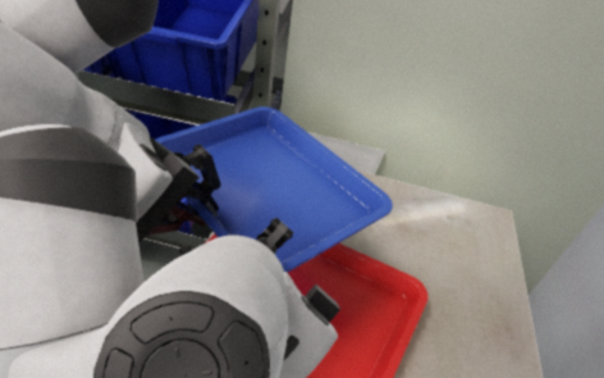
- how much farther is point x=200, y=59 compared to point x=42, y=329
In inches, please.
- Approx. 31.9 in
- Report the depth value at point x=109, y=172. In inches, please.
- Approx. 8.9 in
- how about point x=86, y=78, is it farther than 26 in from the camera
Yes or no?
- Yes
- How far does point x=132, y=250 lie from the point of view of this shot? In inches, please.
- Approx. 9.5 in
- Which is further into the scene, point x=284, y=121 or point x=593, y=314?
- Point x=593, y=314
